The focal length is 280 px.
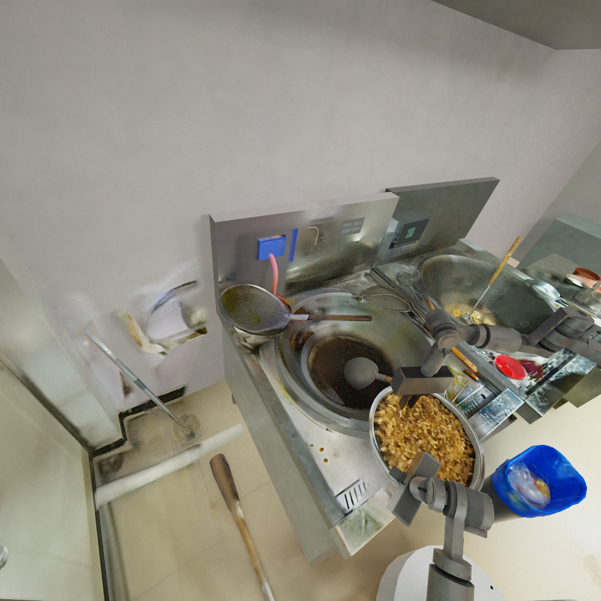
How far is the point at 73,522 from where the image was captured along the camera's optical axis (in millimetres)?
1002

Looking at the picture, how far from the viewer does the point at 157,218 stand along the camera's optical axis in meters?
1.045

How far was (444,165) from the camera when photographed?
5.947ft

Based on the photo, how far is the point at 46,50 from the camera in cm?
66.5

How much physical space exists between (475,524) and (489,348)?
1.400 ft

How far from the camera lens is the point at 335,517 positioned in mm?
845

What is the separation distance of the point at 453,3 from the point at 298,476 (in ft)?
6.157

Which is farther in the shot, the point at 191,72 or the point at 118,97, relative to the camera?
the point at 191,72

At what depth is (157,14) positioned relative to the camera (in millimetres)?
725

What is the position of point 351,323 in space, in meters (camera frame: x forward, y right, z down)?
(1.615, 0.294, 0.133)

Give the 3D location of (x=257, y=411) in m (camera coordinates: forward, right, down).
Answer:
(1.254, -0.189, 0.494)

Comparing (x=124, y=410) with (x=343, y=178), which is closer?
(x=343, y=178)

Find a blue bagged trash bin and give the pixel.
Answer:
[538,476]

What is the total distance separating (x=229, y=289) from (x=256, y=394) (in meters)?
0.467

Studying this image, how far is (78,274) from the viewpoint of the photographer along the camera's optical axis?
1019 mm

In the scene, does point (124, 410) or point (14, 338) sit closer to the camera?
point (14, 338)

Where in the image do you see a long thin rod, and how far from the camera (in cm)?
(182, 432), 155.9 cm

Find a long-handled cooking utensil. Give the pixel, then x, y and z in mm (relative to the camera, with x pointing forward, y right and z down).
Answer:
(262, 307), at (1311, -178, 31)

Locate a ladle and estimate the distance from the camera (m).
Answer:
(361, 373), 1.357 m

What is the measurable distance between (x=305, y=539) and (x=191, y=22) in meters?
1.779

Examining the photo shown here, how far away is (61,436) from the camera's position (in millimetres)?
1140

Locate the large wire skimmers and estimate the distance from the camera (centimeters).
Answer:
(402, 303), 149.5 centimeters
